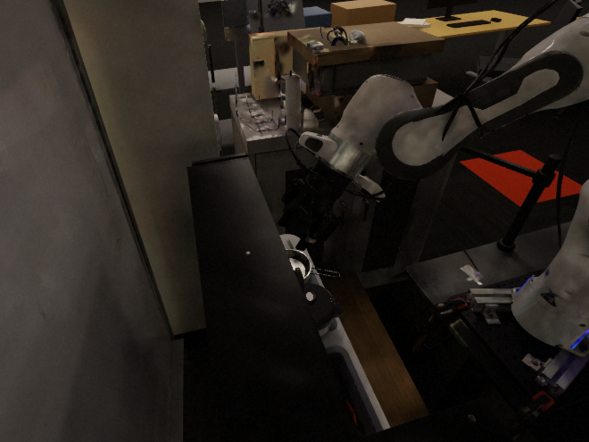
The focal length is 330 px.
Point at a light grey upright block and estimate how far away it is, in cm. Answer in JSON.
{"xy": [288, 100], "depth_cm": 117.8}
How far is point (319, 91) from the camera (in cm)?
116.8
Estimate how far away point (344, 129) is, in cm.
57.9
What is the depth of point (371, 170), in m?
1.398
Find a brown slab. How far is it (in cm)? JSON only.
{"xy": [416, 43], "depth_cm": 112.6}
